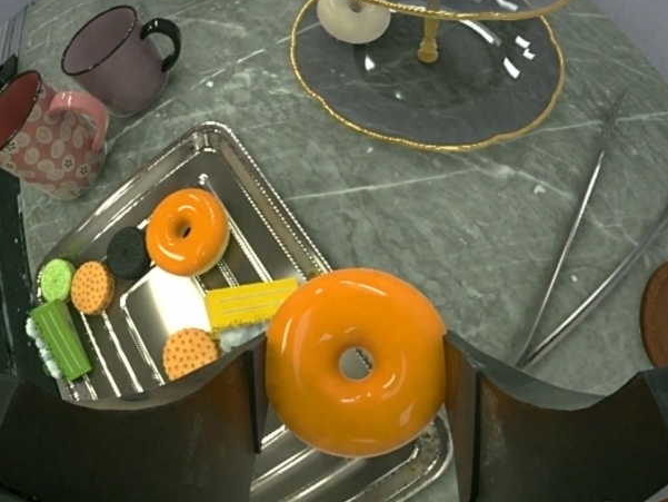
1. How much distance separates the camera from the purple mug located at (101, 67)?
Approximately 28.0 cm.
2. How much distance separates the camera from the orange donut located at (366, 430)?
Approximately 12.4 cm.
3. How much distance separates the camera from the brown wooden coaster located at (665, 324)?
Approximately 23.7 cm.
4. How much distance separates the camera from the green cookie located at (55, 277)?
Approximately 30.1 cm.
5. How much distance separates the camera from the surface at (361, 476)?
Approximately 24.4 cm.
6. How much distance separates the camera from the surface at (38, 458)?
Approximately 3.5 cm.
